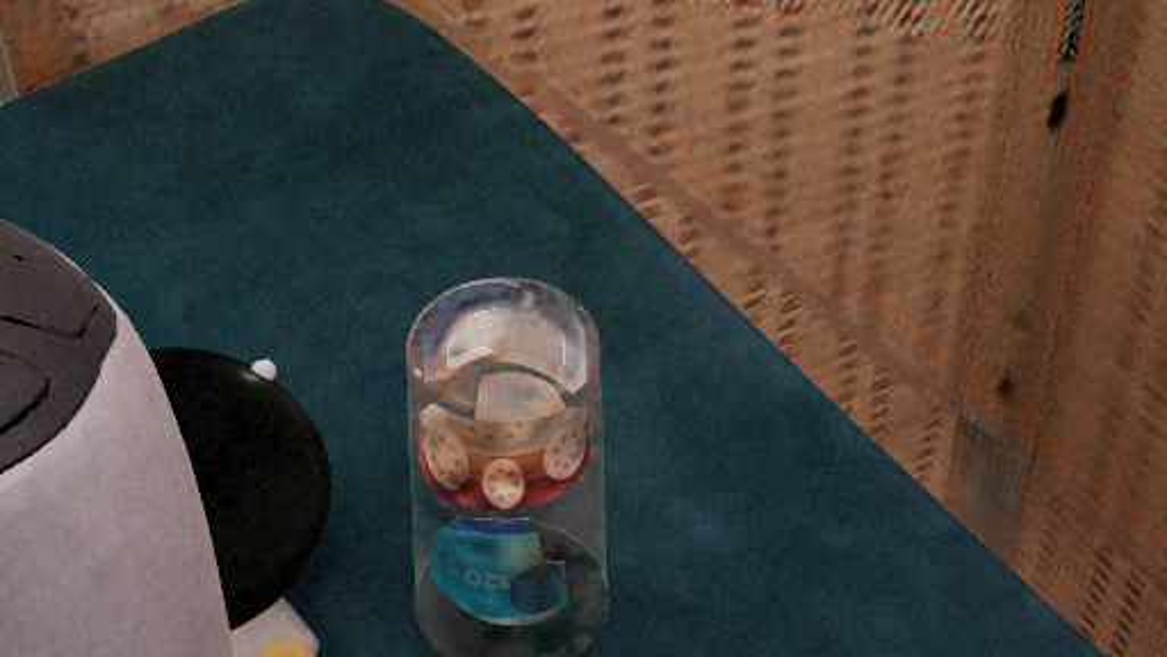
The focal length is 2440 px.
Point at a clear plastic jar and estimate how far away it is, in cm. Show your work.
Pixel: (534, 388)
Edges: (410, 470), (603, 464)
Size in pixels = √((603 − 410)² + (470 − 464)²) = 193 px
Physical size ≈ 5.5 cm
Depth = focal length × physical size ÷ size in pixels = 2440 × 5.5 ÷ 193 = 69.5 cm
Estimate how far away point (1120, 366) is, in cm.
126.6
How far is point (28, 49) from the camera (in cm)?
92.9
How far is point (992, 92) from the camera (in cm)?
118.9
